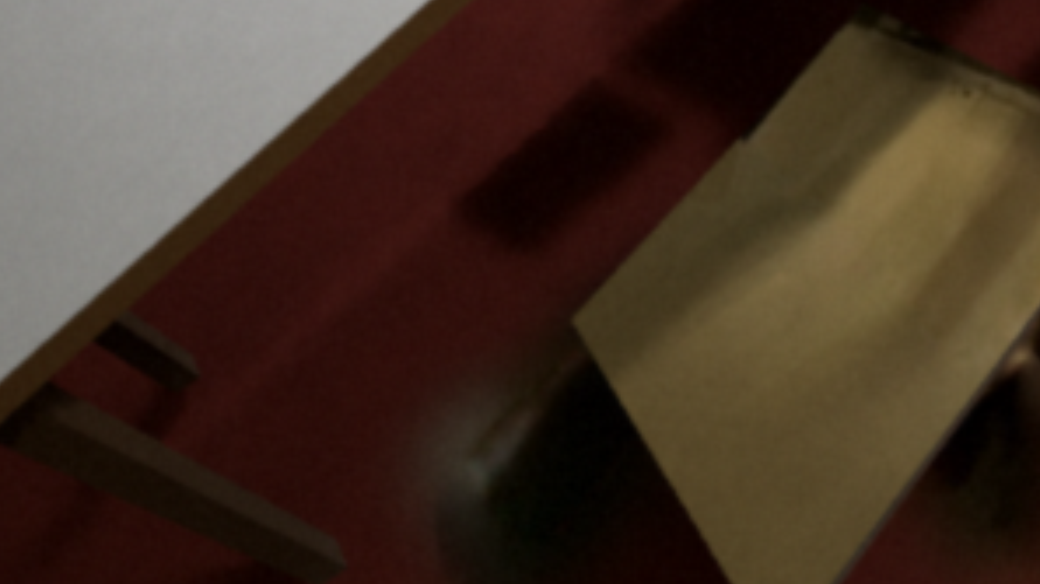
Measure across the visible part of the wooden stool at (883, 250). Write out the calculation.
True size: about 54.6 cm
Opposite edges: (693, 517), (1008, 77)
Size in pixels = sqrt((1008 - 693)^2 + (517 - 77)^2) = 541 px
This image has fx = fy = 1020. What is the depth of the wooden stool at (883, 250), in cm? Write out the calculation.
Distance from the camera = focal length * true size / size in pixels = 1020 * 54.6 / 541 = 102.9 cm
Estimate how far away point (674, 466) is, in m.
0.913
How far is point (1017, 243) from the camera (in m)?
0.959
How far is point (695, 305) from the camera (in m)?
0.995
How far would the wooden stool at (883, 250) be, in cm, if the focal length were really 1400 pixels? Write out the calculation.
Distance from the camera = focal length * true size / size in pixels = 1400 * 54.6 / 541 = 141.3 cm
